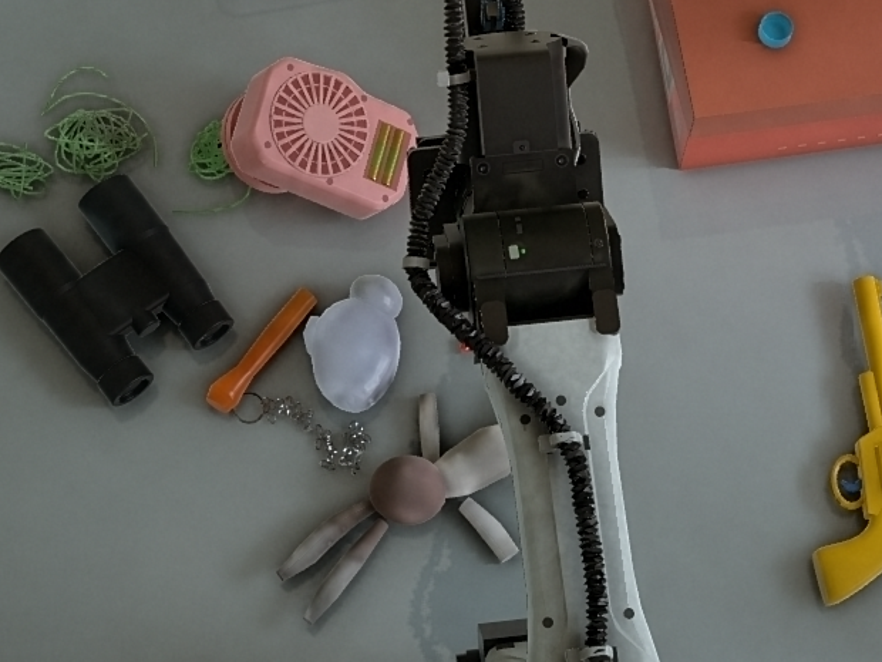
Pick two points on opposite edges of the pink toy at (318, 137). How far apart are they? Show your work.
Real size ≈ 8.2 cm
Edges: (302, 196), (338, 71)
Size in the image = √((338 − 302)² + (196 − 71)²) = 130 px
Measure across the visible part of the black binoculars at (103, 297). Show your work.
Real size ≈ 9.7 cm
Edges: (52, 334), (180, 244)
Size in the image = √((180 − 52)² + (334 − 244)²) = 156 px
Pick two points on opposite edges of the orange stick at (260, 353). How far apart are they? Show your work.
Real size ≈ 9.5 cm
Edges: (213, 406), (314, 296)
Size in the image = √((314 − 213)² + (406 − 296)²) = 149 px
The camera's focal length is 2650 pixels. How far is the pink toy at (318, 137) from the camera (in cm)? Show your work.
Depth = focal length × real size ÷ size in the image = 2650 × 8.2 ÷ 130 = 167.2 cm
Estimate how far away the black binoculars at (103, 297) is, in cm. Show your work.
Depth = focal length × real size ÷ size in the image = 2650 × 9.7 ÷ 156 = 164.8 cm
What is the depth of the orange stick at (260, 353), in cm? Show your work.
Depth = focal length × real size ÷ size in the image = 2650 × 9.5 ÷ 149 = 169.0 cm
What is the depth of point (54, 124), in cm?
172.9
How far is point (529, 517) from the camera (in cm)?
118.2
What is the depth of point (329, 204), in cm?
167.8
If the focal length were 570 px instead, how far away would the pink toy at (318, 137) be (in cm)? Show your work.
Depth = focal length × real size ÷ size in the image = 570 × 8.2 ÷ 130 = 36.0 cm
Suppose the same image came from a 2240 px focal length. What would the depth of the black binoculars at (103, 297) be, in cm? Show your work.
Depth = focal length × real size ÷ size in the image = 2240 × 9.7 ÷ 156 = 139.3 cm
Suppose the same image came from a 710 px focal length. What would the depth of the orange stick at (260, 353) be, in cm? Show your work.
Depth = focal length × real size ÷ size in the image = 710 × 9.5 ÷ 149 = 45.3 cm
